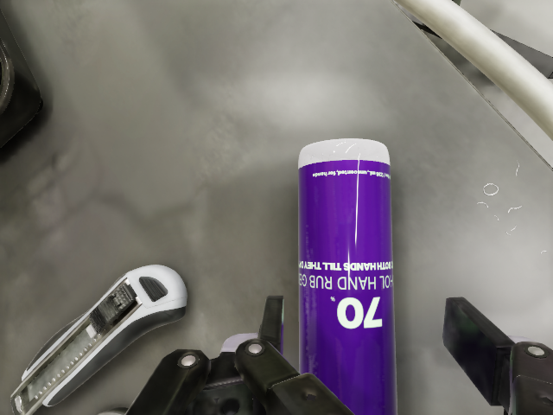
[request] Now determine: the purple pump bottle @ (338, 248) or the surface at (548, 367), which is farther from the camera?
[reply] The purple pump bottle @ (338, 248).
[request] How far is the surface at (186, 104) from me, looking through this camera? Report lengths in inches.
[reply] 10.3 in.
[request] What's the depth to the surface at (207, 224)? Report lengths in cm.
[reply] 24.9 cm.
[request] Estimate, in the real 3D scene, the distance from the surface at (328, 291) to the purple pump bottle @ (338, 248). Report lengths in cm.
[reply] 2.0 cm.
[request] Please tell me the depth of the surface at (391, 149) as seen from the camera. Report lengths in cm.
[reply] 21.8 cm.
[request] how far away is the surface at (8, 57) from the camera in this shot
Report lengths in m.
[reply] 0.255 m.
